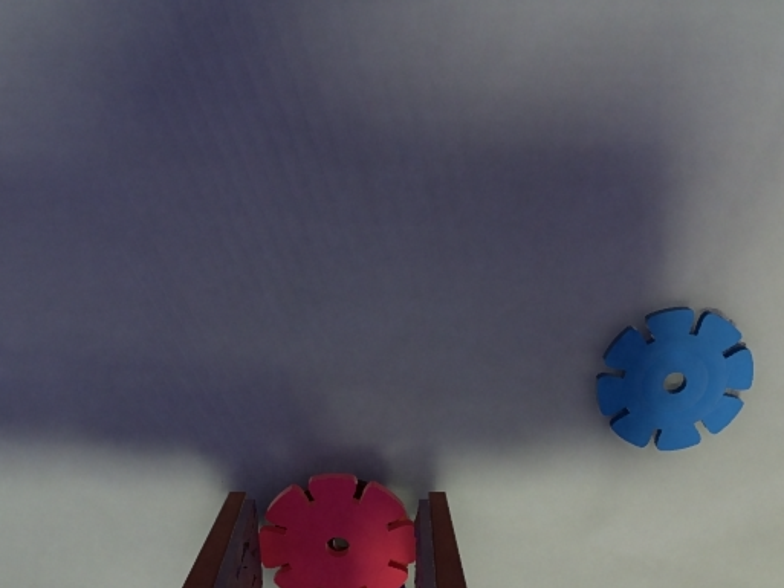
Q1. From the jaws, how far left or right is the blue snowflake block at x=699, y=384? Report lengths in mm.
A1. Around 77 millimeters to the right.

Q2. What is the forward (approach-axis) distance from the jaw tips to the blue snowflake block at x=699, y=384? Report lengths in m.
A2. About 0.015 meters, forward only.

